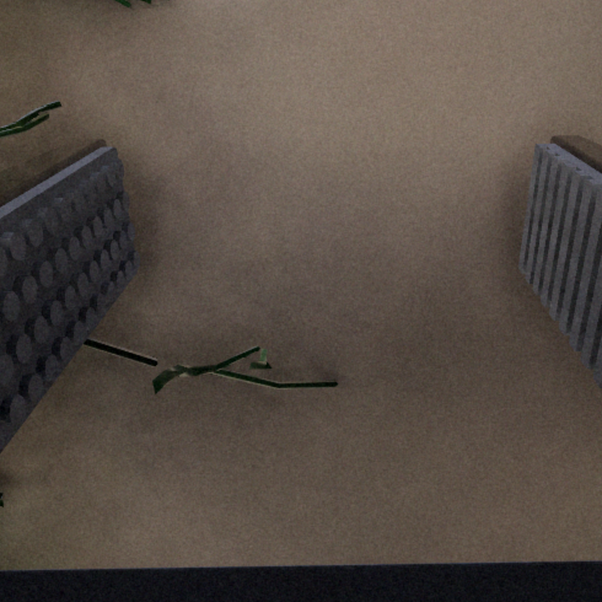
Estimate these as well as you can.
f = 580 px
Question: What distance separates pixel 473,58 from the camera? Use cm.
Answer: Somewhere near 11 cm.

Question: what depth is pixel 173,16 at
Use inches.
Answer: It's 5 in away.

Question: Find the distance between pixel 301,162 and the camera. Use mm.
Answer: 114 mm or so.

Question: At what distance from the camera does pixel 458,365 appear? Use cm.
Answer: I'd say 11 cm.

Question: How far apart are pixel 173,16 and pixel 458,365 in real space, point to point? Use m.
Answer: That's roughly 0.09 m.

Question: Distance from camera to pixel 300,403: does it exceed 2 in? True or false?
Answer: True

